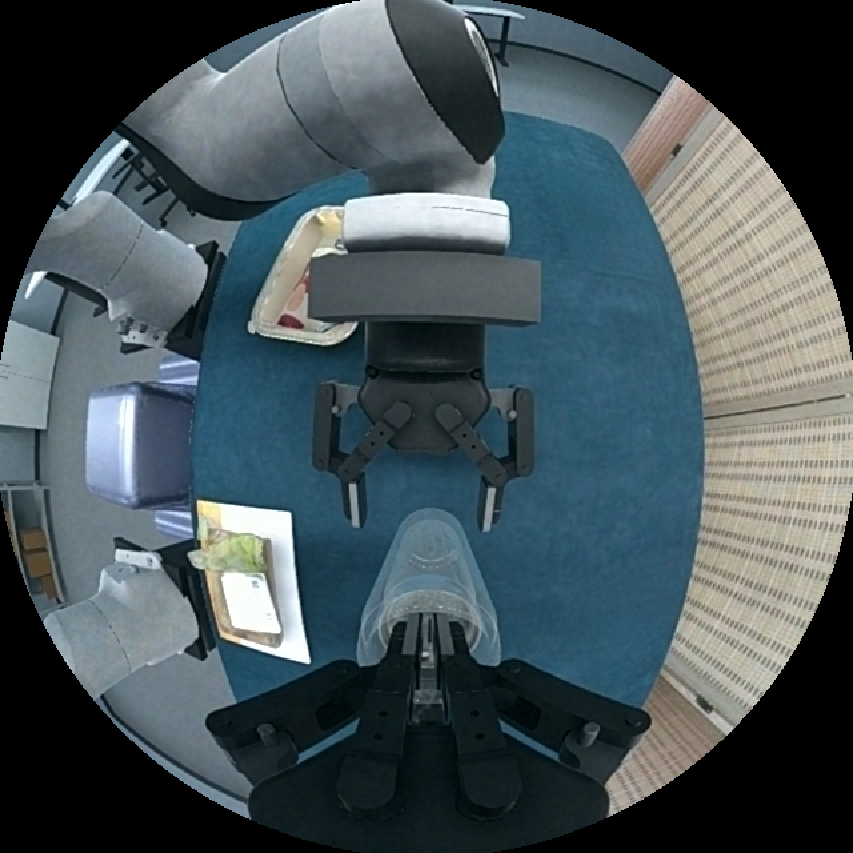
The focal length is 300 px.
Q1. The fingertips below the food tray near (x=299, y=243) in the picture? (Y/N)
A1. Y

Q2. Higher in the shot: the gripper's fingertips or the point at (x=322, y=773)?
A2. the gripper's fingertips

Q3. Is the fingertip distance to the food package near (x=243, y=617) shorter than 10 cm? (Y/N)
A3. N

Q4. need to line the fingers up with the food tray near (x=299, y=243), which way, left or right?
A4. left

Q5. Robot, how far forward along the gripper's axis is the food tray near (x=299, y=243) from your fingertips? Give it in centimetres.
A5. roughly 15 cm

